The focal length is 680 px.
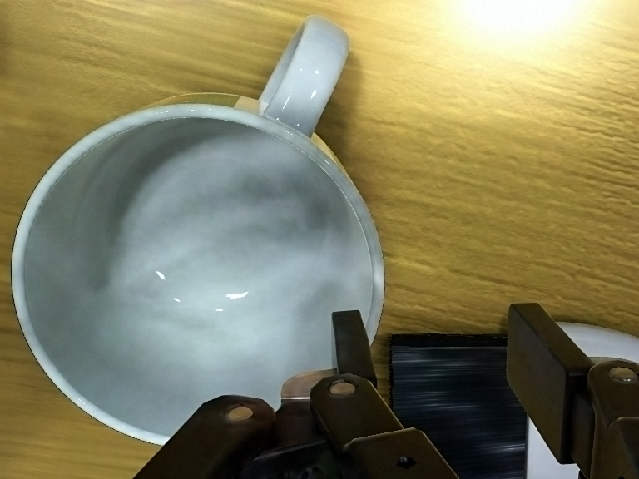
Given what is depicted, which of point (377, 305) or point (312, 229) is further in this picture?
point (312, 229)

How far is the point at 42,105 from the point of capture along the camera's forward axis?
0.286 meters

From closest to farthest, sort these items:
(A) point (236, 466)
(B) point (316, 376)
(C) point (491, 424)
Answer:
(A) point (236, 466) < (B) point (316, 376) < (C) point (491, 424)

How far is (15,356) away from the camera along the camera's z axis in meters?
0.319

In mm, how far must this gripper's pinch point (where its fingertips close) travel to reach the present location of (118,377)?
134

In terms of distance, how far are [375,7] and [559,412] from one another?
197mm

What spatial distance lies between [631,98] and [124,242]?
0.230m

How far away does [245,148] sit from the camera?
0.941 ft

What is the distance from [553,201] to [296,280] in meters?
0.123

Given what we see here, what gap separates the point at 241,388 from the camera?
0.878 feet

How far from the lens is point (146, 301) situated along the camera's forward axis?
0.296m

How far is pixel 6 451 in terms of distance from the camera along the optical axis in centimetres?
33.3

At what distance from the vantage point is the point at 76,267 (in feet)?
0.873

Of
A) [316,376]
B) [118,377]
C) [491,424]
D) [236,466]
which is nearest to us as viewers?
[236,466]

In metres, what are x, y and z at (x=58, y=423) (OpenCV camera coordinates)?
(-0.126, 0.089, 0.330)

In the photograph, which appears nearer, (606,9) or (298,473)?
(298,473)

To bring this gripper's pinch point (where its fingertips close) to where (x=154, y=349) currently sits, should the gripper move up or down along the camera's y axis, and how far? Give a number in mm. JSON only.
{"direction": "down", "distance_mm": 21}

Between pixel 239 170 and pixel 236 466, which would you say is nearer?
pixel 236 466

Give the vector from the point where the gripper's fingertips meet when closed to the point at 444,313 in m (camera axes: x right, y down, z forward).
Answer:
(0.031, 0.010, 0.154)

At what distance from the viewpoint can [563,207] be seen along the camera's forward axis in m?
0.313

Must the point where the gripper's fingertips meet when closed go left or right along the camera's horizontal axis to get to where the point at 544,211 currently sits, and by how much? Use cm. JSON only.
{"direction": "right", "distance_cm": 7.5}

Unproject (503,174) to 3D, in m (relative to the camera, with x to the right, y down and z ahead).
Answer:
(0.083, -0.029, 0.306)

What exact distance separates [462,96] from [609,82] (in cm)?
6.5

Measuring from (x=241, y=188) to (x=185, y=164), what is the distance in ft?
0.085

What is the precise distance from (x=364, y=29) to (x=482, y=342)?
5.93 inches

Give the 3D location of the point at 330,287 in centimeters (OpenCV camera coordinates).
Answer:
(0.5, 2.0, 28.8)

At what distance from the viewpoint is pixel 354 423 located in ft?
0.362
